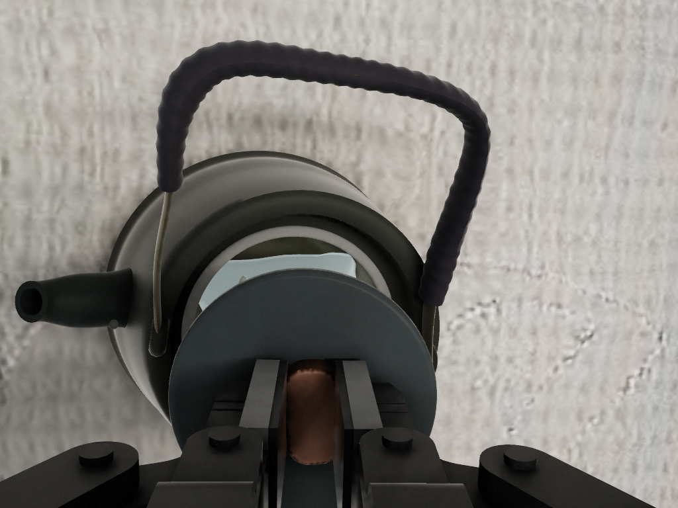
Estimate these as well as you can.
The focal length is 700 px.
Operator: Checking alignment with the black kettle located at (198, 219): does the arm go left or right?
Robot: left
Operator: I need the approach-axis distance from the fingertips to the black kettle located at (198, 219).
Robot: 0.040 m
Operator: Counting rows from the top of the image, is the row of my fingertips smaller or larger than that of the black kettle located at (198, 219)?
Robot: larger
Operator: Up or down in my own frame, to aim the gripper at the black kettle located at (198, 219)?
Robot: up
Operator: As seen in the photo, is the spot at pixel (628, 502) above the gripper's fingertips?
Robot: no
